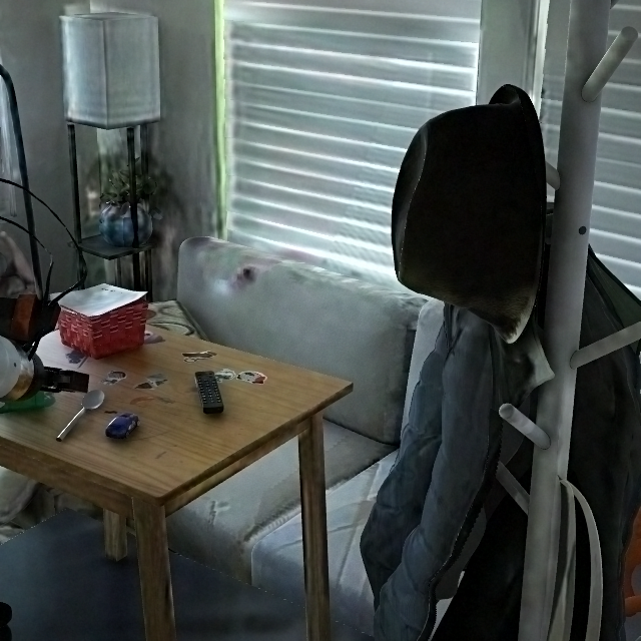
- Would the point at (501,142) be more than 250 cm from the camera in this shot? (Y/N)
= N.
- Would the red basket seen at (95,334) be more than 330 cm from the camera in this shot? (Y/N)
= N.
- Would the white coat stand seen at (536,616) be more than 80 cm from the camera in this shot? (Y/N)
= Y.
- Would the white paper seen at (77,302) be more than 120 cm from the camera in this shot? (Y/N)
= Y.
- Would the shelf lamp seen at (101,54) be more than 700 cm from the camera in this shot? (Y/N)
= N.
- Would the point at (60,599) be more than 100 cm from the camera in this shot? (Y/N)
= Y.
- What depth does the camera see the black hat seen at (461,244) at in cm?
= 118
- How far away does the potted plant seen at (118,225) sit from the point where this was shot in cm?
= 366
